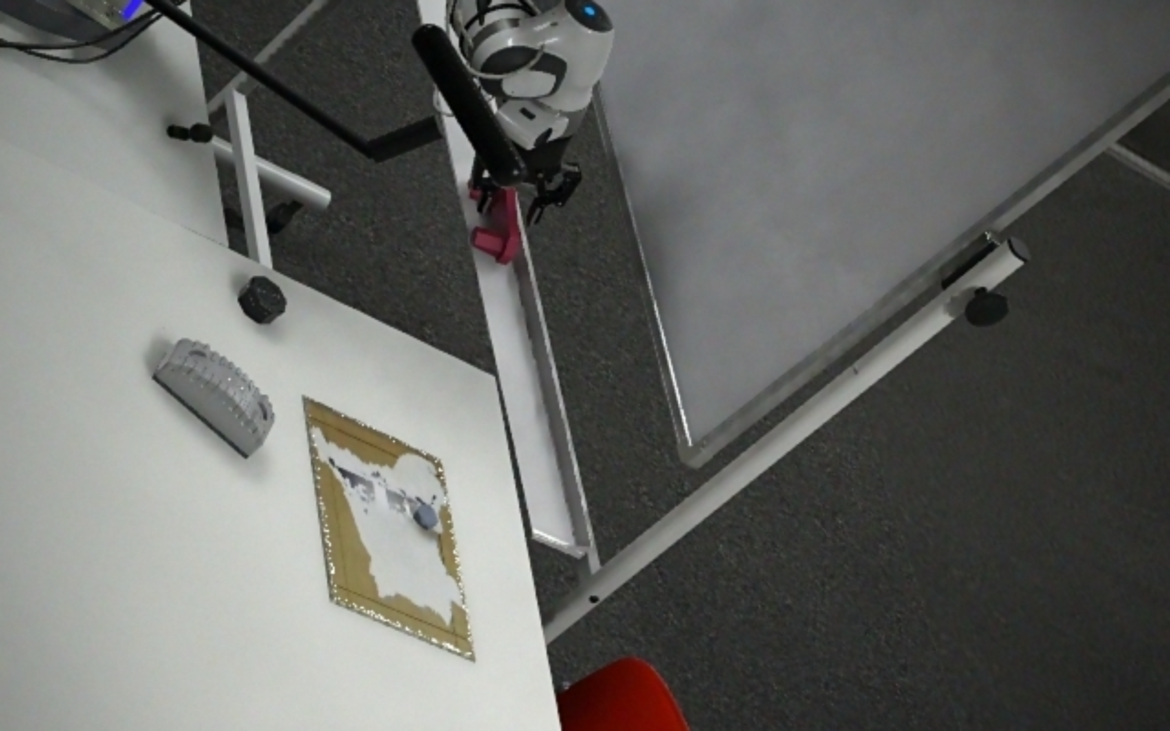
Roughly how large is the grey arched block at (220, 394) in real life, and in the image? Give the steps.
Actual size ≈ 14.1 cm
Edges: (168, 349), (266, 434)
Size in pixels = √((266 − 168)² + (434 − 349)²) = 130 px
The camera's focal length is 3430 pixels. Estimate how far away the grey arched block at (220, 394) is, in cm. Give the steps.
Distance from the camera = focal length × actual size / size in pixels = 3430 × 14.1 / 130 = 372.0 cm
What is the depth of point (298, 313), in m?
3.98
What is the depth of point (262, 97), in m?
5.70
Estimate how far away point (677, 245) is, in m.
4.26
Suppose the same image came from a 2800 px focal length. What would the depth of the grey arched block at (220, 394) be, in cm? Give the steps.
Distance from the camera = focal length × actual size / size in pixels = 2800 × 14.1 / 130 = 303.7 cm
